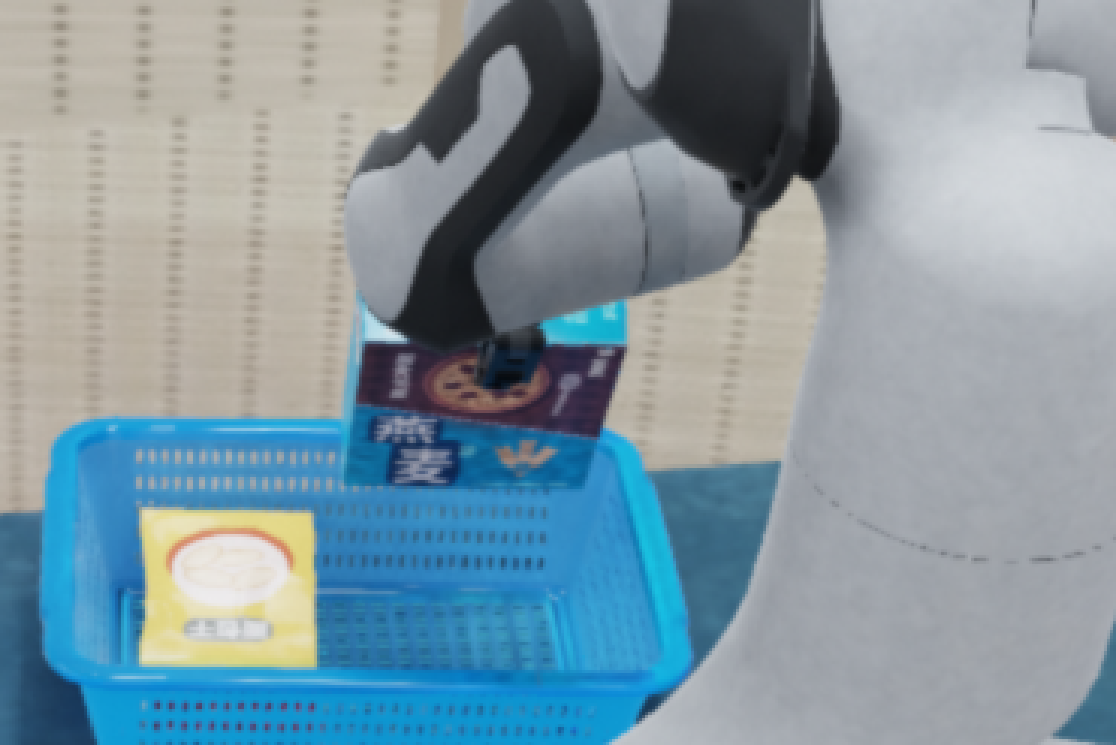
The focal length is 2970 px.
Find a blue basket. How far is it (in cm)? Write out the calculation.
Position in the image: (589, 544)
Edge pixels: (39, 601), (687, 610)
Apparent size = sqrt((687 - 39)^2 + (610 - 601)^2) = 648 px
Actual size ≈ 35.2 cm
Depth = focal length * actual size / apparent size = 2970 * 35.2 / 648 = 161.3 cm
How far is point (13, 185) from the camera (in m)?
2.36
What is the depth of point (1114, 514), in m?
0.88
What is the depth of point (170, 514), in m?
1.75
